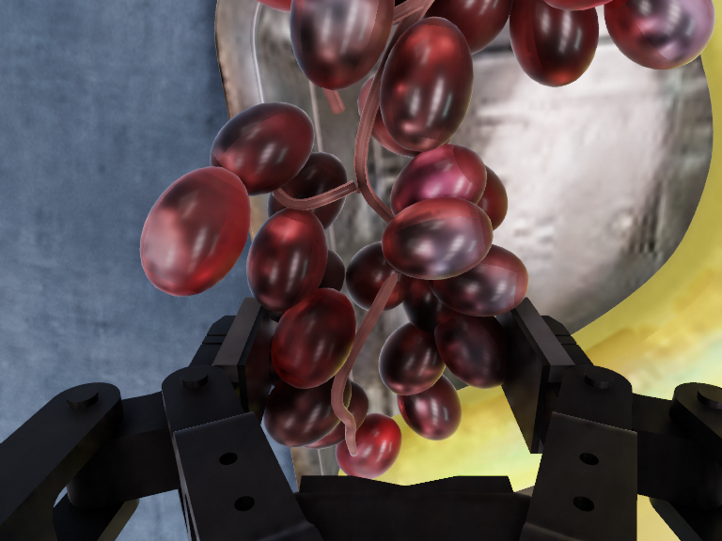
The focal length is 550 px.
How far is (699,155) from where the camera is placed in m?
0.171

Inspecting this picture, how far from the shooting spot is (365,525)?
72mm

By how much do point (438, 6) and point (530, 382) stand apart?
0.082m

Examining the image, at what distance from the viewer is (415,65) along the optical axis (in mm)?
98

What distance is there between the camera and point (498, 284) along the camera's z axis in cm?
12.3

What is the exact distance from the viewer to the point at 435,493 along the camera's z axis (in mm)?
77

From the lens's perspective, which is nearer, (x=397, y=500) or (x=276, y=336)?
(x=397, y=500)

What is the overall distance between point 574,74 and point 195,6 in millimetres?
109

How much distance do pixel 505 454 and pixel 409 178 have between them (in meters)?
0.098

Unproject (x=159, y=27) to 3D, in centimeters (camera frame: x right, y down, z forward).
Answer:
(-5.9, -7.2, 16.1)

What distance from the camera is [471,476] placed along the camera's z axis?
0.082m

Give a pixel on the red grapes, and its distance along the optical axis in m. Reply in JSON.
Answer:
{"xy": [454, 185], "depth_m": 0.116}

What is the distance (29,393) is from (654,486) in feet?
0.680

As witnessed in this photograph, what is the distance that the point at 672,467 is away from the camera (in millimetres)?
97

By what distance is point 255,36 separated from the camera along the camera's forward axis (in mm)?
146

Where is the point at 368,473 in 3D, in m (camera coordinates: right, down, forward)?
(0.002, 0.058, 0.155)

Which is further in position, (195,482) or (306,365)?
(306,365)

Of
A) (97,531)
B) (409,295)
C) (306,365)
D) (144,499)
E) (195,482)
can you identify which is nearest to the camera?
(195,482)
